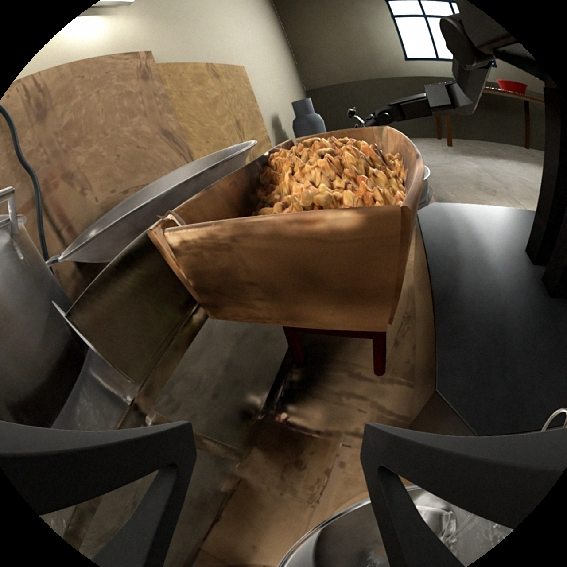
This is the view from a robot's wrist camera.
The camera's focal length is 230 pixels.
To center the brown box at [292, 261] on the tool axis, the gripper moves one centimetre to the right and eight centimetres up.
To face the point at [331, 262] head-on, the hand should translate four centimetres to the right and seven centimetres up.
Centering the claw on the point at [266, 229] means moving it one centimetre to the left and ten centimetres up.
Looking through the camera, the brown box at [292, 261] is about twenty-one centimetres away.
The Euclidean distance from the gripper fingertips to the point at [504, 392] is thirty-two centimetres.
